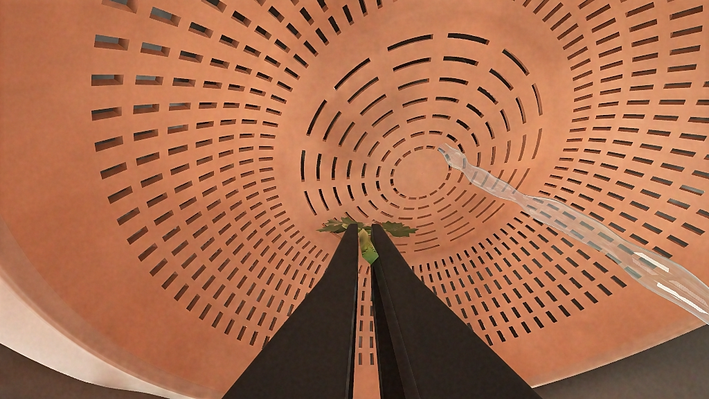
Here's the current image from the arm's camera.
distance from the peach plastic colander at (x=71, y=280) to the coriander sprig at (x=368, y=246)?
3.4in.
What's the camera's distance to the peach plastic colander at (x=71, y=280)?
2.8in.
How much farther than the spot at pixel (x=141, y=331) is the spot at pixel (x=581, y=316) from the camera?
2.8in.
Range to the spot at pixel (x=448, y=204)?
6.9in.
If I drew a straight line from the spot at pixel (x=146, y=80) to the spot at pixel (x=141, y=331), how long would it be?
3.6in.
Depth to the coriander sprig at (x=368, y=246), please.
2.4in.
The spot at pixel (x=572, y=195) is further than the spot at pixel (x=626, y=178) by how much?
0.9in.
